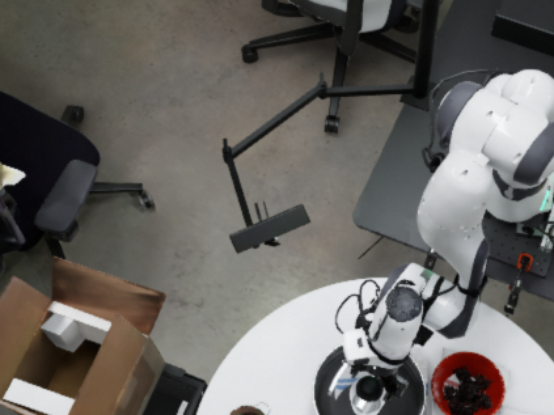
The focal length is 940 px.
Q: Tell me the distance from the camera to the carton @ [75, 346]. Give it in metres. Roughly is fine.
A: Around 2.3 m
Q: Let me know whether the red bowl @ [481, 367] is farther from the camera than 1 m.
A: Yes
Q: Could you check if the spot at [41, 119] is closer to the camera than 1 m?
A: No
